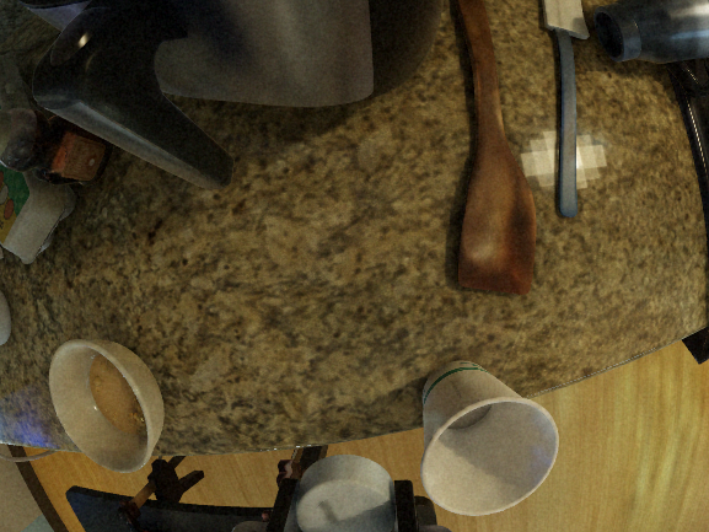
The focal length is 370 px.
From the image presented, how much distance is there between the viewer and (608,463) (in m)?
1.16

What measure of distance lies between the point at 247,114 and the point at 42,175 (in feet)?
0.63

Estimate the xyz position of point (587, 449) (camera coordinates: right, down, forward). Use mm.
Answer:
(951, 755, 1160)

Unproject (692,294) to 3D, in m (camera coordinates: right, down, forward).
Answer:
(0.360, 0.030, 0.273)

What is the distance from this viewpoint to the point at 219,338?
12.00 inches

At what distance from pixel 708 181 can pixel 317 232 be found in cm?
41.1

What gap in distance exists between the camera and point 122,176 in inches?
11.85

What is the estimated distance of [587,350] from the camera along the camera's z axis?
286 mm

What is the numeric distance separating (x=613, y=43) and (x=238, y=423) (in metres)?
0.52

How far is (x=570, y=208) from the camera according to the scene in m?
0.27

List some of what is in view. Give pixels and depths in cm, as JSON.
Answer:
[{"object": "metal container", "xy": [671, 14], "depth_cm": 17.7}, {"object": "white bowl", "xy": [124, 447], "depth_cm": 28.4}, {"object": "paper cup", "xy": [483, 441], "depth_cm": 26.2}, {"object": "wooden utensil", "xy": [490, 230], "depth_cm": 27.3}]

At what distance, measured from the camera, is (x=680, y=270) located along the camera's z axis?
27.3 centimetres

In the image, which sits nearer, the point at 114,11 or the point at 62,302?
the point at 114,11

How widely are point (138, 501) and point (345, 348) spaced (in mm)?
405

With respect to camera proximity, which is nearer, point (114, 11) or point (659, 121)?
point (114, 11)

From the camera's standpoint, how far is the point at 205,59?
15.9cm

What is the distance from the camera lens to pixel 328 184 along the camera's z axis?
11.41 inches

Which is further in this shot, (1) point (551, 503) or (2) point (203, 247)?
(1) point (551, 503)
